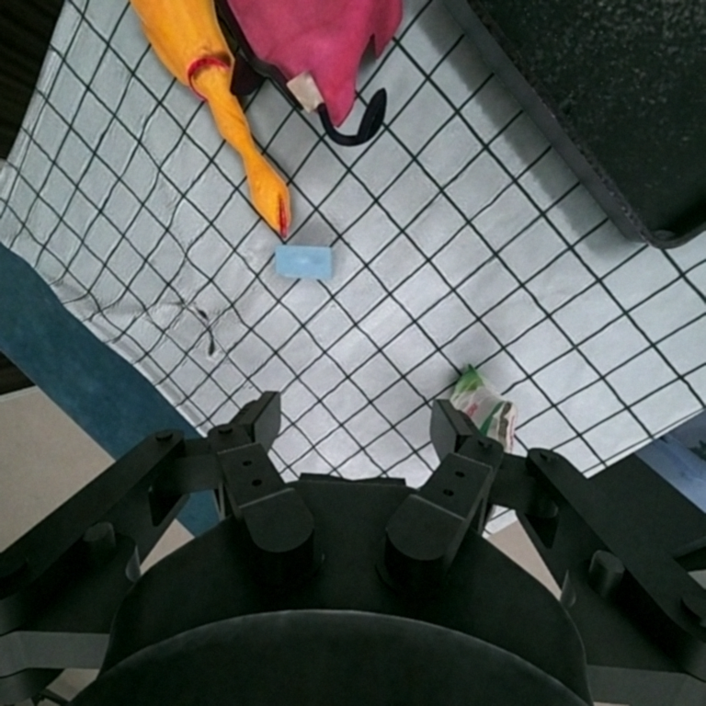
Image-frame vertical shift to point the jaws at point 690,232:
Up.
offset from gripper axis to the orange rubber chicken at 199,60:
Left 137 mm, up 243 mm.
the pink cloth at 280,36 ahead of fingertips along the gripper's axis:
155 mm.
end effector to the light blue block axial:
133 mm.
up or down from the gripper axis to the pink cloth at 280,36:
Up.
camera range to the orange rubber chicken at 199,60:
260 mm.
